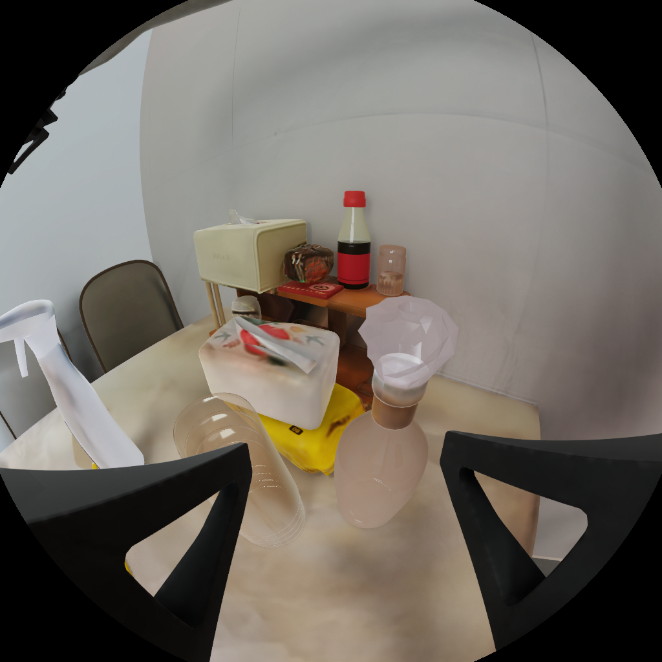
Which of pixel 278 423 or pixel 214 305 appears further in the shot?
pixel 214 305

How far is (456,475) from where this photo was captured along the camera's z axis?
62 millimetres

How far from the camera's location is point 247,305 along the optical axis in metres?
0.499

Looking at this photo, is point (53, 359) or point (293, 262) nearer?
point (53, 359)

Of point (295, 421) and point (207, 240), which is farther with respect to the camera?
point (207, 240)

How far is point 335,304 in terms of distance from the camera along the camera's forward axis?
0.338 meters

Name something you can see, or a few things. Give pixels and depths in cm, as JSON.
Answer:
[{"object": "white spray bottle", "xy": [97, 418], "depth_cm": 17.3}, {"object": "dark sauce bottle", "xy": [347, 264], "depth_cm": 35.8}, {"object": "translucent pinkish bottle", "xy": [364, 467], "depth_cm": 14.2}, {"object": "cream tissue box", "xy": [230, 255], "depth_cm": 37.0}, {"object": "white tissue pack", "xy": [262, 353], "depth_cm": 24.0}]

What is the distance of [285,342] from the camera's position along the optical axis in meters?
0.257

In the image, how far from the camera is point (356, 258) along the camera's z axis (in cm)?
35.0

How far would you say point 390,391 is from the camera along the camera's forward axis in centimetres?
12.0

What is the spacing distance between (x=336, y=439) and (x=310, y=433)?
0.033 m

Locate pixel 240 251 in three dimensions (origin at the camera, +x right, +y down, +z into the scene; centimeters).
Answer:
(-14.0, -12.2, 35.3)

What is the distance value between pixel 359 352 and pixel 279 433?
0.246 m

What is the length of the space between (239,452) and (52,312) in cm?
27.2

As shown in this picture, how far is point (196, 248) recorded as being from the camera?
16.55 inches

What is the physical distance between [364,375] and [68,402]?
1.360 ft

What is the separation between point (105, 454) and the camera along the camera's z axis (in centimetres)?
17.4

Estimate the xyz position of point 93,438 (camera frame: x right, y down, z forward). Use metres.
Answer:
(-0.257, 0.117, 0.162)
